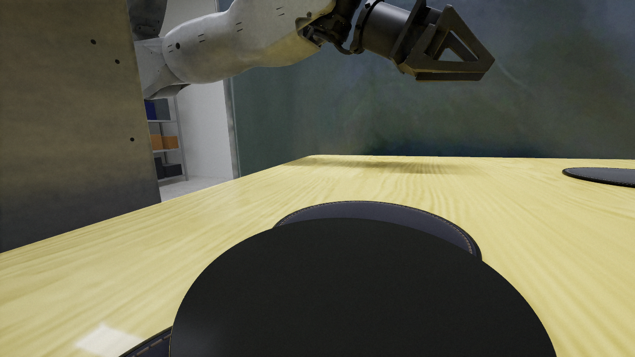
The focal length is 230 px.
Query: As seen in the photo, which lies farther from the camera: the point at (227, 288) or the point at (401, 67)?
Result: The point at (401, 67), I'd say.
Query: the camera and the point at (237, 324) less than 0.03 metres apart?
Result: no
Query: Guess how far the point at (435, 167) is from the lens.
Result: Somewhere near 0.347 metres.
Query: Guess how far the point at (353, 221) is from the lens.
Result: Approximately 0.137 metres.
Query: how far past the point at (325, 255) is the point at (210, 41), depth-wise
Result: Something like 0.279 metres.
